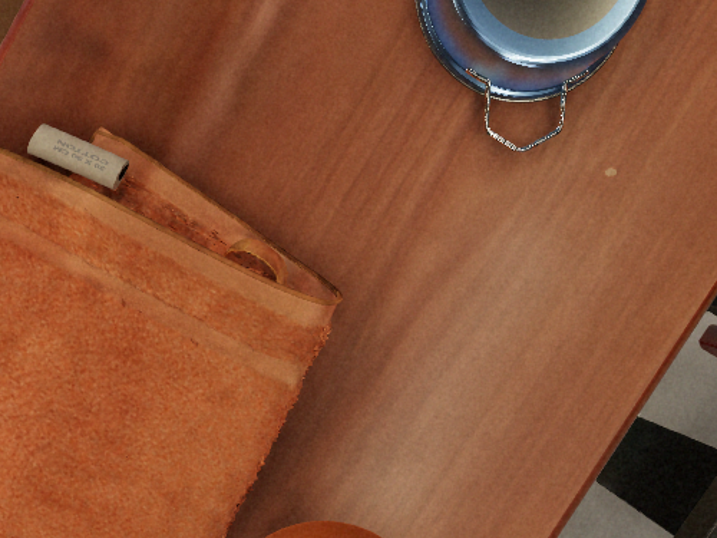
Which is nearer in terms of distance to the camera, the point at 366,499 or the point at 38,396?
the point at 38,396

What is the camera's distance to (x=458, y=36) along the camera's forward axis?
0.26 m

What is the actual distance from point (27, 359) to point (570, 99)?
0.27m

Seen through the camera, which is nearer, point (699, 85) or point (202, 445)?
point (202, 445)

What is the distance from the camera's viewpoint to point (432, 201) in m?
0.28

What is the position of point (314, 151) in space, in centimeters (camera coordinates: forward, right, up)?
(28.1, -2.1, 5.3)

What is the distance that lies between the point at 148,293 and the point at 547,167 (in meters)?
0.19

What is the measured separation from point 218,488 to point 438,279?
13.7 cm

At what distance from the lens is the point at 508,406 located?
289 millimetres

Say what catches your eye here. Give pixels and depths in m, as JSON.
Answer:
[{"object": "orange folded towel", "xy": [88, 392], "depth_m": 0.244}]

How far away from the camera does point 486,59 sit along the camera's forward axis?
0.851ft

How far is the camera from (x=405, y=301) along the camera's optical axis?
0.28 meters

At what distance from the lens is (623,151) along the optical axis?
291mm

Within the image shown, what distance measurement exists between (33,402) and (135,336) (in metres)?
0.05

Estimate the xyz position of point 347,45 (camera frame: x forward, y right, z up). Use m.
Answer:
(0.281, -0.006, 0.101)

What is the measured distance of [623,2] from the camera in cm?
25.6

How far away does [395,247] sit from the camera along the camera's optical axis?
28.4cm
